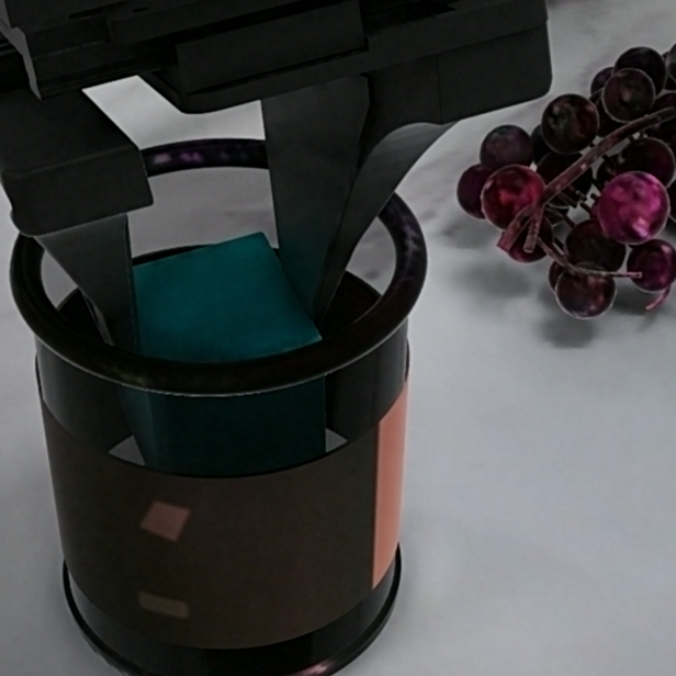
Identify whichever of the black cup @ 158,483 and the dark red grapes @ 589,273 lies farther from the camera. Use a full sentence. From the camera's viewpoint, the farther of the black cup @ 158,483 and the dark red grapes @ 589,273 is the dark red grapes.
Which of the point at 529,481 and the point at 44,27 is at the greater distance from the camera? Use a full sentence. Comparing the point at 44,27 and the point at 529,481, the more distant object is the point at 529,481.
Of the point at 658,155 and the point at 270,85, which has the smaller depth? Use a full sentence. For the point at 658,155 versus the point at 270,85, closer to the camera is the point at 270,85.
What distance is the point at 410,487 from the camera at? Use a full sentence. From the lens, the point at 410,487 is about 43.3 cm away.
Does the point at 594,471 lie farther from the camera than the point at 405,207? Yes
